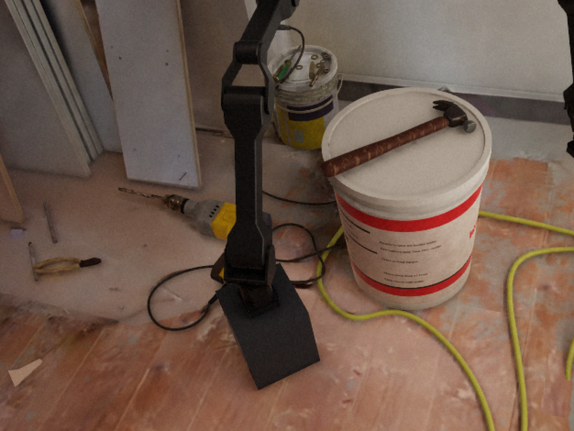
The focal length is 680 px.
- What's the camera's distance to the spot at column 66, row 81? Reply in plain English.
- The camera is separated from the spot at column 66, row 81 by 6.0 ft.
- What's the camera's distance to the spot at column 282, row 293? Reply in plain English.
- The camera is separated from the spot at column 282, row 293 by 4.3 ft.
- What's the camera's distance to the grooved strip seen at column 91, row 134? Reply in plain English.
- The camera is separated from the grooved strip seen at column 91, row 134 by 6.4 ft.
